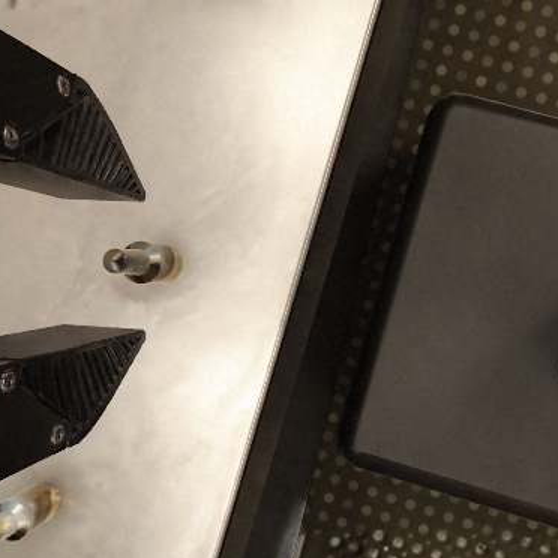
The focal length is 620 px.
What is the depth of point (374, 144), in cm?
111.4
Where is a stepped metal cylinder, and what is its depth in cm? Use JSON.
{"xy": [122, 261], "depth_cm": 19.9}
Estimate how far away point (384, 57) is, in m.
0.284
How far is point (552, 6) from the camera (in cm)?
106.7
